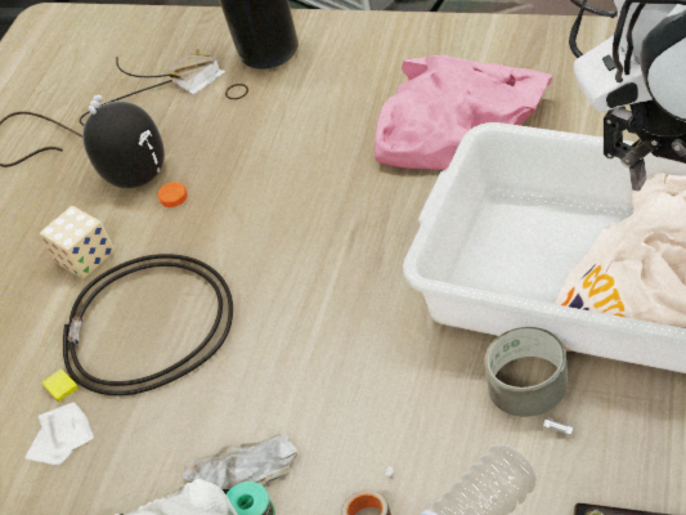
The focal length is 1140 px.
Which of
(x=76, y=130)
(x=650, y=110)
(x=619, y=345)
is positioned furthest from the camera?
(x=76, y=130)

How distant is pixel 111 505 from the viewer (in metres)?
1.23

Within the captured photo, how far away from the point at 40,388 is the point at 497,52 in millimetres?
772

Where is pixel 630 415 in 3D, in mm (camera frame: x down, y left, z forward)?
(166, -302, 1183)

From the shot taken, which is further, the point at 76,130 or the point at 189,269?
the point at 76,130

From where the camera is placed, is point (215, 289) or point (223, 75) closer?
point (215, 289)

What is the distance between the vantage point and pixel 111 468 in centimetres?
126.4

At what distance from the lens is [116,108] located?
1.52 metres

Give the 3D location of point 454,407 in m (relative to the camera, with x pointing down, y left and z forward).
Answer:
(0.163, -0.122, 1.232)

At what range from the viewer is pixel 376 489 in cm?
118.1

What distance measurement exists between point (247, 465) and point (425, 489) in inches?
7.73

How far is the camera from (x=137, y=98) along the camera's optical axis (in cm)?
170.2

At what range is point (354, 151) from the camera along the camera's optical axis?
1539 mm

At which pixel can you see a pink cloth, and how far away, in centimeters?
(445, 83), 152.7 centimeters

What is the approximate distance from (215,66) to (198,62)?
24mm

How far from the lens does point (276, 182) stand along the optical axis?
1527 mm

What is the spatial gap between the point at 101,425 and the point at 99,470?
6.1cm

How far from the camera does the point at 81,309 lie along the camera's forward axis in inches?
55.80
